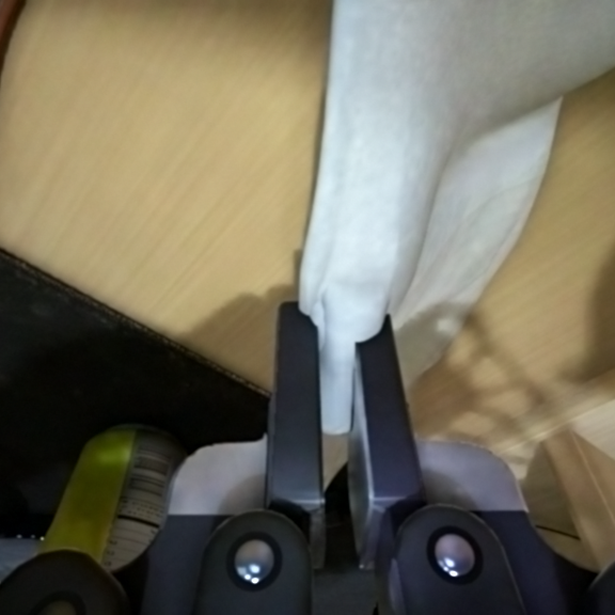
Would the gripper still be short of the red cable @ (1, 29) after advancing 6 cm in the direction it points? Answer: yes
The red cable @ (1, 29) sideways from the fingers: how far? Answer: left by 9.6 cm
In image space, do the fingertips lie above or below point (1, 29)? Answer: below
